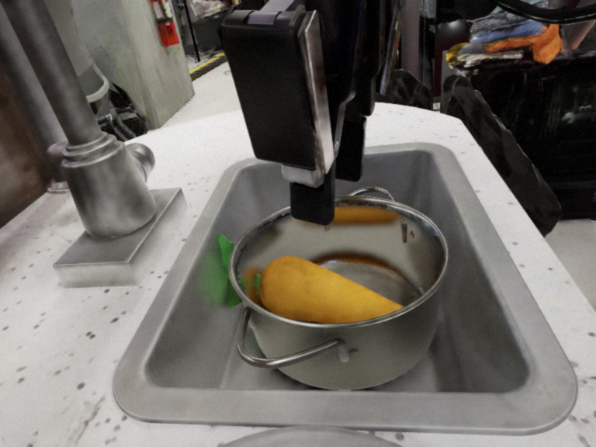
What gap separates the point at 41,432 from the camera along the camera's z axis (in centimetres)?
16.2

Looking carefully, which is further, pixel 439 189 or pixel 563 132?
pixel 563 132

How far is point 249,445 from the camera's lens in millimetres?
136

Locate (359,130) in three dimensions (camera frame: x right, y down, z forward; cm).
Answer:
(3.3, -5.0, 22.6)

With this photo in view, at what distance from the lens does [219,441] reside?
0.151 m

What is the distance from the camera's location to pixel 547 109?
41.17 inches

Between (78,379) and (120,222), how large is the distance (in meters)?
0.095

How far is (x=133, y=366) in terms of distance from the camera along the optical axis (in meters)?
0.182

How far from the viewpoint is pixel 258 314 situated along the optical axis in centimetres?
22.0

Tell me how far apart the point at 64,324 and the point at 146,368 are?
6.8 centimetres

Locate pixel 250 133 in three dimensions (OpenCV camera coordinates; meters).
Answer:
(-0.019, -0.035, 0.158)

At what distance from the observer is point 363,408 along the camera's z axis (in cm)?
15.3

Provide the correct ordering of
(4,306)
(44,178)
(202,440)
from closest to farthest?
(202,440) → (4,306) → (44,178)

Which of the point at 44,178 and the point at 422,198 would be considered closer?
the point at 422,198

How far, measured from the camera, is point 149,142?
0.459 metres

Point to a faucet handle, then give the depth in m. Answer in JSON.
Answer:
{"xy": [147, 157], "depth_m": 0.288}

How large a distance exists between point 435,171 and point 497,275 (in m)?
0.129

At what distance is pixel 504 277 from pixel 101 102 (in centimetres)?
178.4
